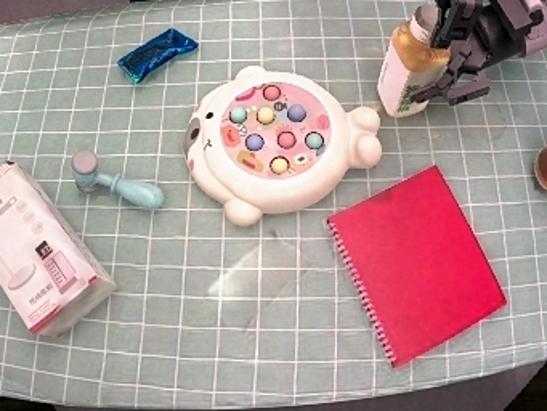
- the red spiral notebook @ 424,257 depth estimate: 0.596 m
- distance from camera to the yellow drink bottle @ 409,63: 0.534 m
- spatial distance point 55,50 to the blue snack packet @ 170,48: 0.211 m
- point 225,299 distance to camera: 0.594 m
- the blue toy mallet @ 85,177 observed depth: 0.587 m
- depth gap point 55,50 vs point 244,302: 0.120 m
